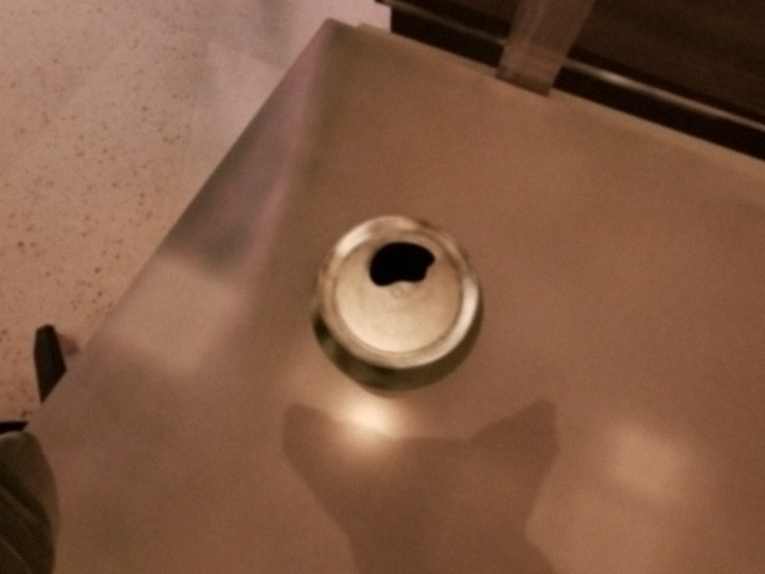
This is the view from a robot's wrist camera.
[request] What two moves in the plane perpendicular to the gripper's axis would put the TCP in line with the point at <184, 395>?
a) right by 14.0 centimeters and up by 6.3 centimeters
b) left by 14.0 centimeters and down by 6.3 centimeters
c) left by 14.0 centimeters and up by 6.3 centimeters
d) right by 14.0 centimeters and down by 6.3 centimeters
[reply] b
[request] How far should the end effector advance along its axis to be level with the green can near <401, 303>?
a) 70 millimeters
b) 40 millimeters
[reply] b
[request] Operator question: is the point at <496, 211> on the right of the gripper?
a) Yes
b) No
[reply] a
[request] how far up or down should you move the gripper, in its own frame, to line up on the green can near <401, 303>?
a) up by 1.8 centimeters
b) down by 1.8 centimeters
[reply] a
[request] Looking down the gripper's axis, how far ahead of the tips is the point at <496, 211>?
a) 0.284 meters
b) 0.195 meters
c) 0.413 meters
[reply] b
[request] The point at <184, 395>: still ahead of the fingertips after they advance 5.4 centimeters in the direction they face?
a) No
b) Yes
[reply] b
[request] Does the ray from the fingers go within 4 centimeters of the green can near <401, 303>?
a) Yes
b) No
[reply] a
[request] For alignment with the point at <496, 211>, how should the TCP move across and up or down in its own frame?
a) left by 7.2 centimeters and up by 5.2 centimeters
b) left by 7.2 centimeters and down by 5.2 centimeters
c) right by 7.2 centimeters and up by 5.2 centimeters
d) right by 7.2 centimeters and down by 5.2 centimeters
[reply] c
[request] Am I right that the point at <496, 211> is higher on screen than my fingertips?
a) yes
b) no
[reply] a
